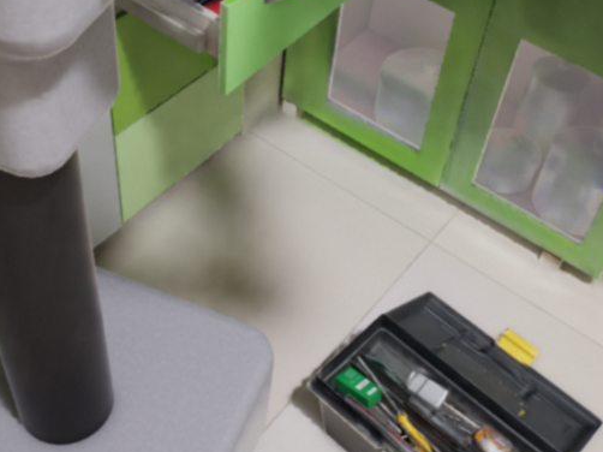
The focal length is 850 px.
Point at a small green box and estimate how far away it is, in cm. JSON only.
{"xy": [368, 397], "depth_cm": 138.4}
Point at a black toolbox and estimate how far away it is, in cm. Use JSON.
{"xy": [441, 333], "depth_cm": 158.2}
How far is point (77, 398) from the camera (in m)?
1.08
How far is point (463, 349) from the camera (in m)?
1.56
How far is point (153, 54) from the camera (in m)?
1.51
